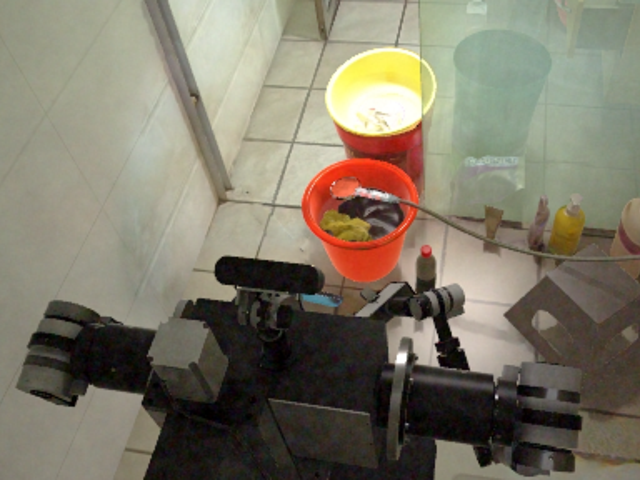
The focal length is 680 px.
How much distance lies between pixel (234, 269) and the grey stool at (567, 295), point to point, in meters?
1.07 m
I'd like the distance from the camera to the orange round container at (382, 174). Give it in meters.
2.05 m
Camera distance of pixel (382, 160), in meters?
2.08 m
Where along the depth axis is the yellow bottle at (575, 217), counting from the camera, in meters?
1.96 m
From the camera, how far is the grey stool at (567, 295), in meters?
1.74 m
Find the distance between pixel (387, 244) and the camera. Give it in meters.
1.92 m
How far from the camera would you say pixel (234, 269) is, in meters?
1.00 m
